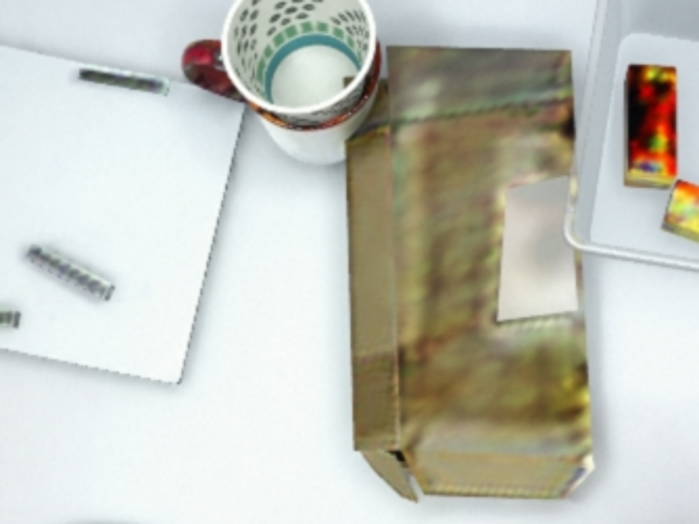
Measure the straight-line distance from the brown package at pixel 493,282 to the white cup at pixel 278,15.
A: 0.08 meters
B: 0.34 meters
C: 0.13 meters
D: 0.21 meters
D
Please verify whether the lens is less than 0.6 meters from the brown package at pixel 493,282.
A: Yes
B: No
B
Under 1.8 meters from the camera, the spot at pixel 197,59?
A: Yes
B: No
A
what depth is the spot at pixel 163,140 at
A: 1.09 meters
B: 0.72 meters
A
